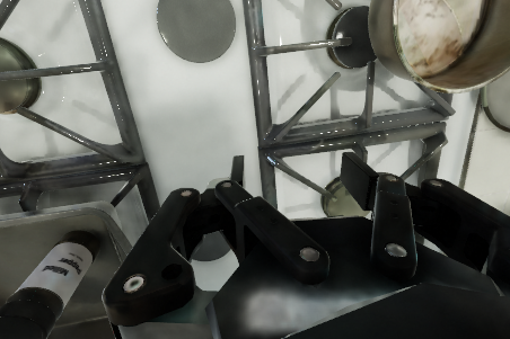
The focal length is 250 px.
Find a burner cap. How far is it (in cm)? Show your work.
Position in the image: (194, 26)
Opposite edges: (157, 20), (235, 20)
Size in the image = 235 - 157 = 78 px
Actual size: about 8.0 cm
Distance from the camera = focal length * actual size / size in the image = 250 * 8.0 / 78 = 25.6 cm
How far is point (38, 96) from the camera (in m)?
0.283
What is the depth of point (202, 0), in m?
0.252
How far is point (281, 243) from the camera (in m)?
0.076
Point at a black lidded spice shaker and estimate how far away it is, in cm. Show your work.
Position in the image: (51, 283)
Opposite edges: (41, 261), (75, 290)
Size in the image = sqrt((75 - 41)^2 + (290 - 261)^2) = 45 px
Actual size: about 4.4 cm
Distance from the camera = focal length * actual size / size in the image = 250 * 4.4 / 45 = 24.4 cm
